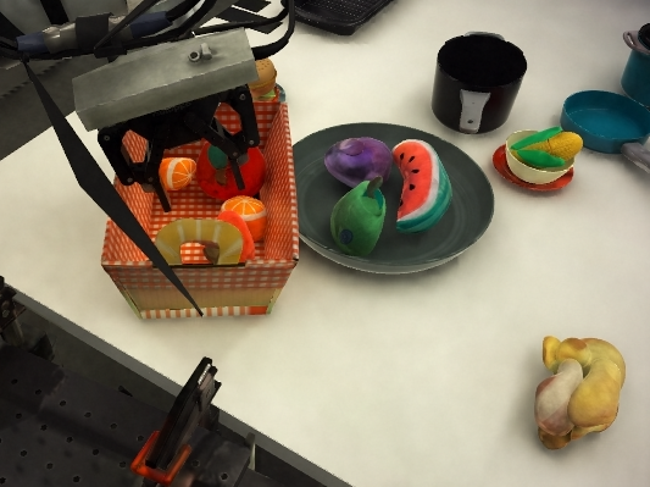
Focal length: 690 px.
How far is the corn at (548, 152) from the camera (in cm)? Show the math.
Physical size ≈ 4.5 cm
Opposite edges: (541, 131), (553, 166)
Size in pixels = √((553 − 541)² + (166 − 131)²) = 37 px
Distance from the camera = focal length × physical size ÷ size in pixels = 690 × 4.5 ÷ 37 = 83.9 cm
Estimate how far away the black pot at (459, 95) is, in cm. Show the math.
Physical size ≈ 10.7 cm
Opposite edges: (434, 76), (519, 89)
Size in pixels = √((519 − 434)² + (89 − 76)²) = 86 px
Distance from the camera = focal length × physical size ÷ size in pixels = 690 × 10.7 ÷ 86 = 85.8 cm
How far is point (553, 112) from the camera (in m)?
0.96
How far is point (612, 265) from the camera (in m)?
0.76
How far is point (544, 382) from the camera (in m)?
0.58
